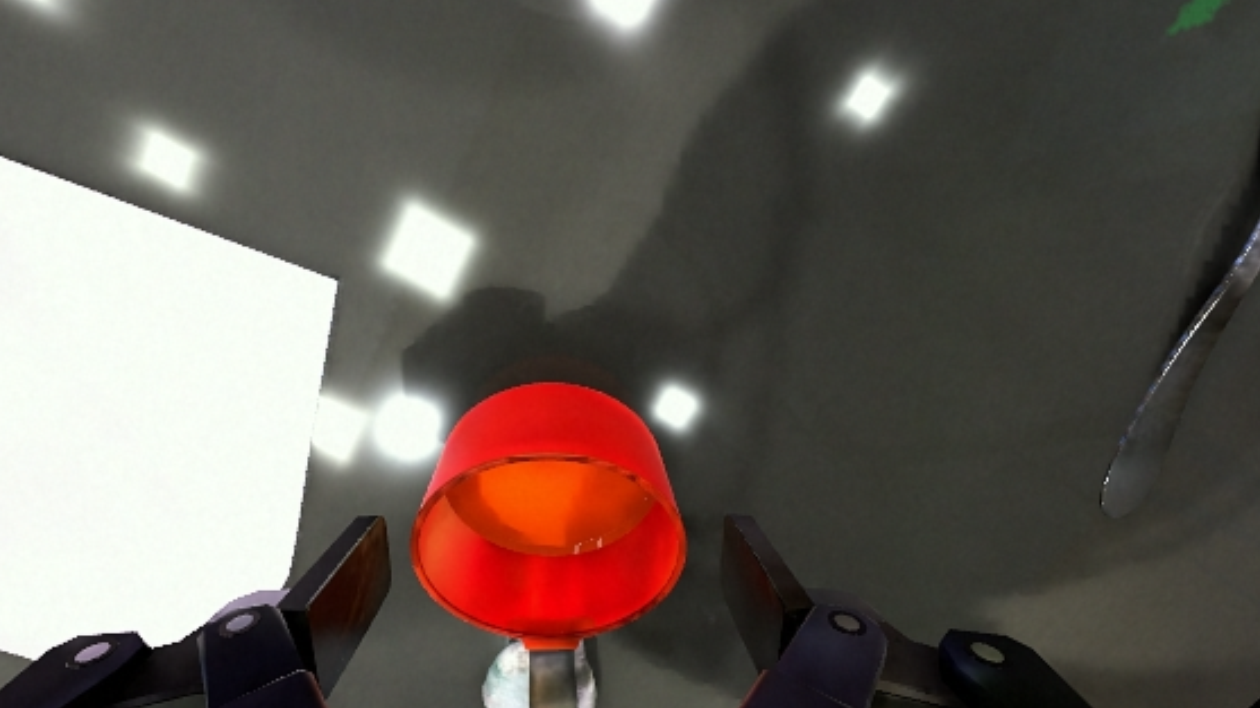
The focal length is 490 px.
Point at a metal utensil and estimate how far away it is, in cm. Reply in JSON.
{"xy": [1136, 480], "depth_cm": 17.1}
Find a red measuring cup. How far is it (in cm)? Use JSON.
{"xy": [530, 534], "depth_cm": 16.8}
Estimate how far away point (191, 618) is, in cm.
17.6
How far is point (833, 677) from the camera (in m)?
0.070
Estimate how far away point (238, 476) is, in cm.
16.1
